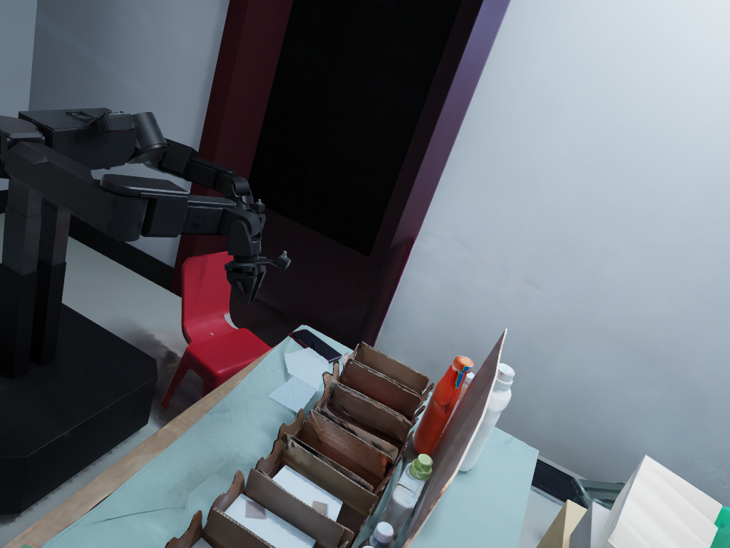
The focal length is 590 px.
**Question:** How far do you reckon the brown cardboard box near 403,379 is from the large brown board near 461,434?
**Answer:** 40 cm.

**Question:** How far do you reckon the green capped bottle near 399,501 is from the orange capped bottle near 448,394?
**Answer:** 36 cm.

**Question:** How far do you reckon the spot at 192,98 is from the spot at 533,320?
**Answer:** 168 cm.

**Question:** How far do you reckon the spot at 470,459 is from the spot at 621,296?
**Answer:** 93 cm.

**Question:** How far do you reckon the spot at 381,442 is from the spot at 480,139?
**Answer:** 126 cm.

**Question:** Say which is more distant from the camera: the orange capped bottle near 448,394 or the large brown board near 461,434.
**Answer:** The orange capped bottle.

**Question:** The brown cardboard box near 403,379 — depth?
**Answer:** 158 cm.

